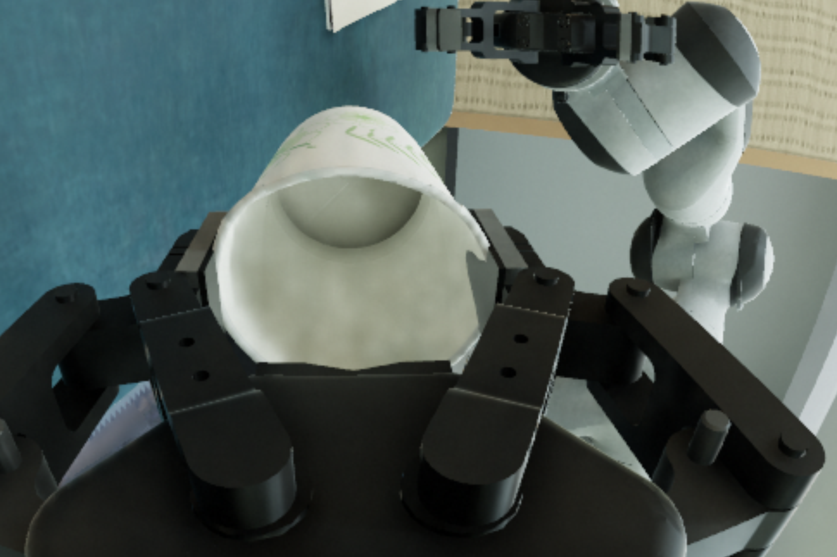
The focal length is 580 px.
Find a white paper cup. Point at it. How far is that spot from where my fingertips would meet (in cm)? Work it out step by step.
Where the fingertips would meet: at (351, 245), depth ~ 15.5 cm
White paper cup: at (378, 231), depth ~ 21.2 cm
Ahead = object depth - fingertip depth = 21.2 - 15.5 = 5.7 cm
Right of the fingertips ~ 1.0 cm
Down from the fingertips ~ -0.2 cm
Distance = sqrt(ahead**2 + right**2 + down**2) = sqrt(5.7**2 + 1.0**2 + (-0.2)**2) = 5.8 cm
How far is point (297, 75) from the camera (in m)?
0.471
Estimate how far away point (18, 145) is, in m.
0.238
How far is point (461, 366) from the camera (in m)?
0.575
